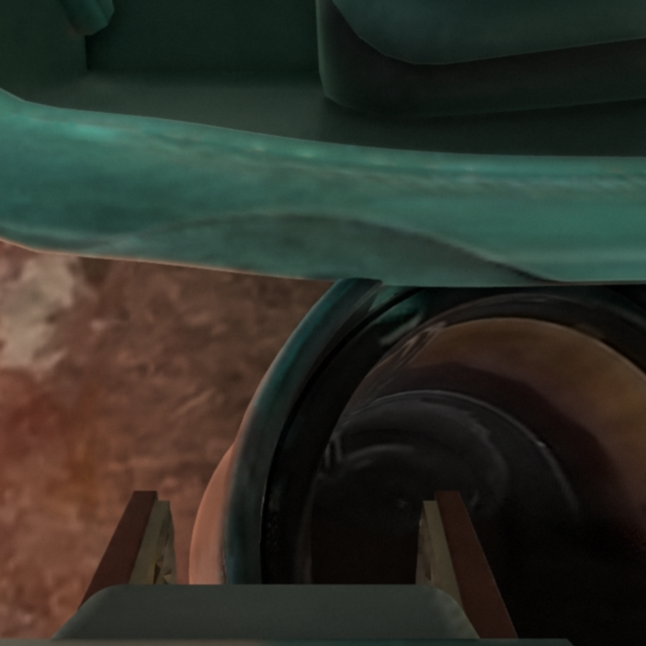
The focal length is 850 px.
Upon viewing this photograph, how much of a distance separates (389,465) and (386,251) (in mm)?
84

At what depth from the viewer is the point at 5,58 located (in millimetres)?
168

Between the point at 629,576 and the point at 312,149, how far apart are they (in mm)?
113

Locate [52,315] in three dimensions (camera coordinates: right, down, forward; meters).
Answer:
(-0.068, -0.002, 0.212)

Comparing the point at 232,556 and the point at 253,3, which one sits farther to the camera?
the point at 253,3

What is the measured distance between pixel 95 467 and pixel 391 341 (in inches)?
4.15

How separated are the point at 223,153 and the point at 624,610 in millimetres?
123

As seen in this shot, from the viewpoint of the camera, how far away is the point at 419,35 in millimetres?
168

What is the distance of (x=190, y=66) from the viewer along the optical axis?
0.229m

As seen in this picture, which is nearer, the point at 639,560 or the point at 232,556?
the point at 232,556

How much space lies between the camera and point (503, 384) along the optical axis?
0.172 m

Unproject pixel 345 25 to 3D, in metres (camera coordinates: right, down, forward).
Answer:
(0.005, -0.064, 0.183)

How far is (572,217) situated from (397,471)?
88 millimetres

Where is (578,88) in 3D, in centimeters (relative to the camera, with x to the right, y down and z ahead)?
(6.1, -5.6, 20.4)

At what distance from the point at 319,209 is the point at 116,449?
0.114 m

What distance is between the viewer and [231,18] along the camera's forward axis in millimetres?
233

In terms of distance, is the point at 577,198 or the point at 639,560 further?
the point at 639,560

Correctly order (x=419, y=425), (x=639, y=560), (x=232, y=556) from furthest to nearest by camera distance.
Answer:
(x=419, y=425)
(x=639, y=560)
(x=232, y=556)

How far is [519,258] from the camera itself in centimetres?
12.2

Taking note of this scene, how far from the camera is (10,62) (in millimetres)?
170

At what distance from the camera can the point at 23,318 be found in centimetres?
21.1

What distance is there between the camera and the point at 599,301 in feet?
0.478

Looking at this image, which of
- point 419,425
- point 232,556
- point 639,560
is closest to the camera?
point 232,556
